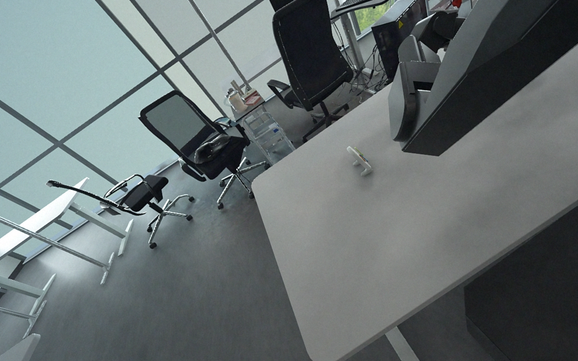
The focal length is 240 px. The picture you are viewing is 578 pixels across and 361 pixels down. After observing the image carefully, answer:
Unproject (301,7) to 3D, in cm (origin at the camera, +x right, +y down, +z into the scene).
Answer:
(8.2, -109.6, 149.4)

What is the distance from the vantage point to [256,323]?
1394 mm

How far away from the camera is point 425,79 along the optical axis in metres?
0.405

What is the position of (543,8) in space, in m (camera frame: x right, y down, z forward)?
(0.194, -0.132, 0.175)

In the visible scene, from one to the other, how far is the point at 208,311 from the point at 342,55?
2.093 m

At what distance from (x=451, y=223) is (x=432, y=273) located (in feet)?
0.389

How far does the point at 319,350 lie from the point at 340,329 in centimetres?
5.7

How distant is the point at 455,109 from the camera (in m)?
0.295

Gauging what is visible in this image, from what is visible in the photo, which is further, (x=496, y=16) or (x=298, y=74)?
(x=298, y=74)

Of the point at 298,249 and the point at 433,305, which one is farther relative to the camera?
the point at 433,305

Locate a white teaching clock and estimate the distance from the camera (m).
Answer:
(354, 155), 0.673 m

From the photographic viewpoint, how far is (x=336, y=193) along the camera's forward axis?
0.721 metres

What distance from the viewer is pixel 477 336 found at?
80.2 centimetres

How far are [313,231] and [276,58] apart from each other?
196.8 centimetres

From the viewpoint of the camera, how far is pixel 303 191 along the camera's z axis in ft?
2.632

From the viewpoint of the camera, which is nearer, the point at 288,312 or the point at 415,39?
the point at 415,39

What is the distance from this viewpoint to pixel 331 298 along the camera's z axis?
52.7cm

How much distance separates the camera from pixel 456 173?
569mm
